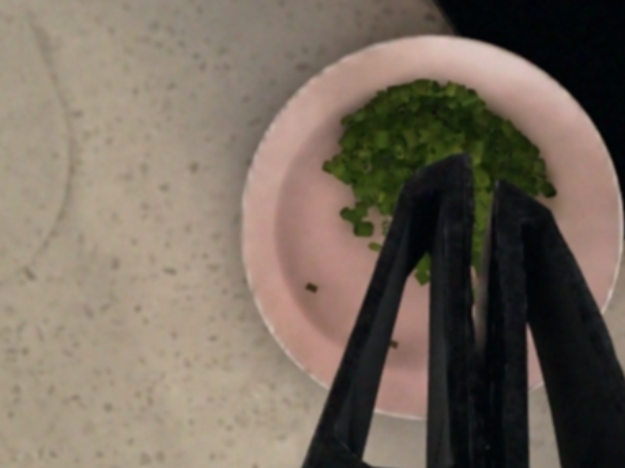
point (622,343) depth: 33.3cm.
point (622,343) to the pink bowl @ (315,261) straight line: 11.5cm.
range to point (300,415): 33.0cm.
distance between point (334,11) and point (180,442): 16.3cm.
point (300,415) / point (81,177) distance: 11.4cm.
the pink bowl @ (315,261) depth estimate: 32.8cm.
point (146,45) ↔ point (482,127) distance: 12.2cm.
